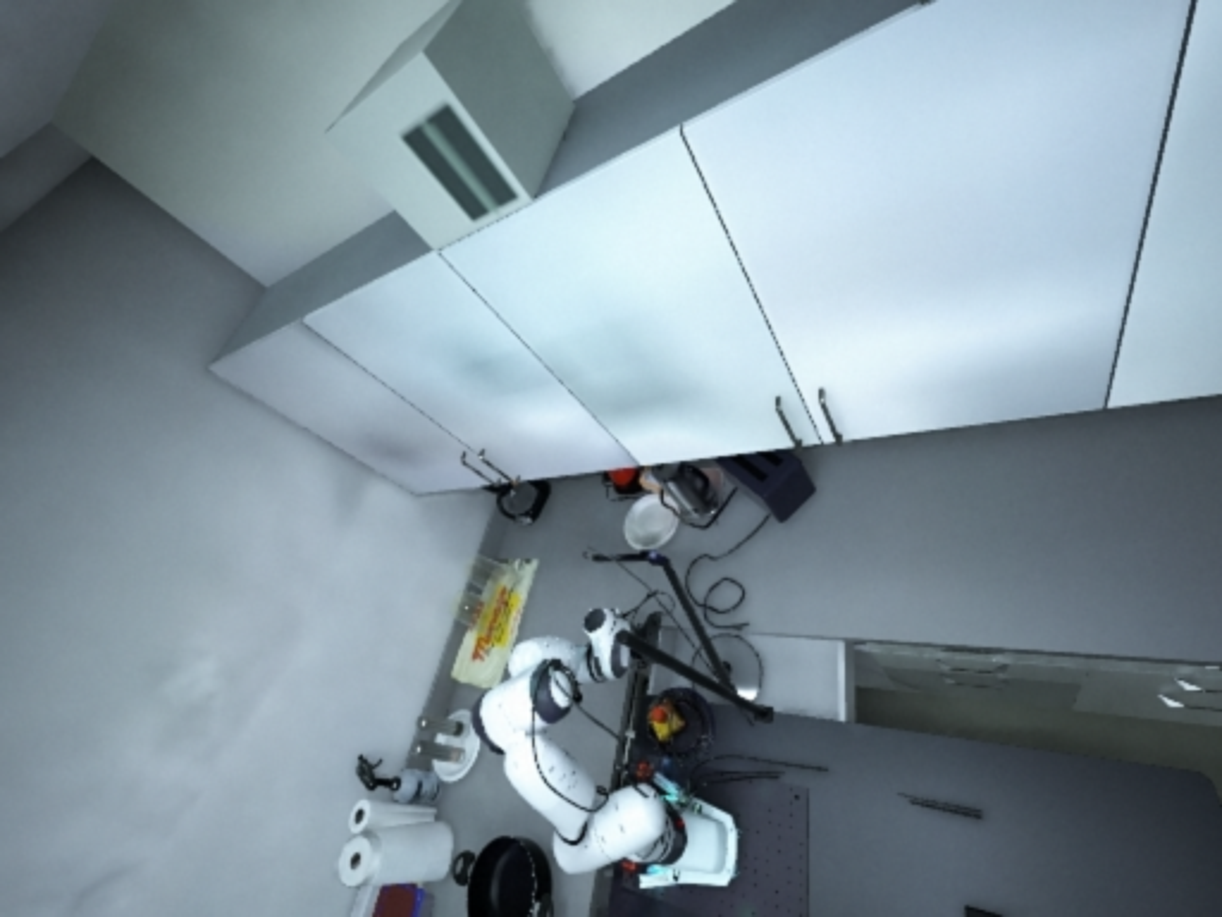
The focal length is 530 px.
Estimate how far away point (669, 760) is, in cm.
144.5
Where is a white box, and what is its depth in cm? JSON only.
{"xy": [478, 149], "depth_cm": 76.7}
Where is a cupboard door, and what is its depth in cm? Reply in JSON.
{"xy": [650, 333], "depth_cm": 101.2}
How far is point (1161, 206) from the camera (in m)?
0.646
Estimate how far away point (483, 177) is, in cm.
80.5
